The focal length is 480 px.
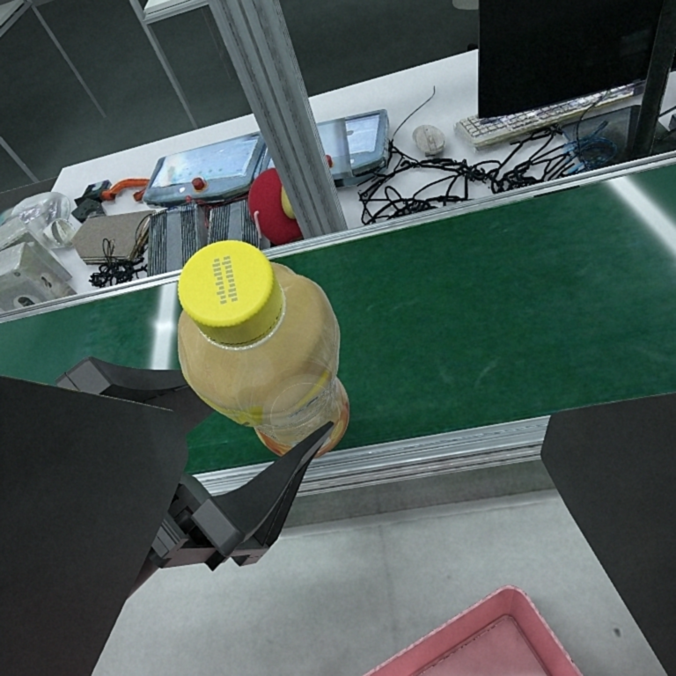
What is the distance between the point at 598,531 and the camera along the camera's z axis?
7.9 cm

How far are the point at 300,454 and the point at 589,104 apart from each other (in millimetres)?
1124

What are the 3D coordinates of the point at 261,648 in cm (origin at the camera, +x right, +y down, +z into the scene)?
(-8.1, 32.9, 50.5)

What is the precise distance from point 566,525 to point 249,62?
22.97 inches

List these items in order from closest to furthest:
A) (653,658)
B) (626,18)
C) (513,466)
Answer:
(653,658) < (513,466) < (626,18)

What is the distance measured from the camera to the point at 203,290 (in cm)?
15.0

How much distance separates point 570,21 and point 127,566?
0.979 m

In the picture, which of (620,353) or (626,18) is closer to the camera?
(620,353)

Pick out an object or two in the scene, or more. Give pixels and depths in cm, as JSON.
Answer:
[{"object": "teach pendant", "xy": [236, 157], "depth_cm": 109.2}]

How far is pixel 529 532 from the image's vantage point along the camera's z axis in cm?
50.8

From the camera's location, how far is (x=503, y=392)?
0.392 meters

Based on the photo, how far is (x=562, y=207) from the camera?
49.8 cm

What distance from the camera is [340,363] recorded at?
1.472 ft

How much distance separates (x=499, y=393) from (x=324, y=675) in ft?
1.111

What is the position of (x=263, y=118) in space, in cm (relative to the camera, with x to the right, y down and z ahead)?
(-8.2, -24.3, 52.7)

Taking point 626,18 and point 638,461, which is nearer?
point 638,461

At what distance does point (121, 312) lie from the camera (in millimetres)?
572

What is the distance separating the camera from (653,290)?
1.356ft
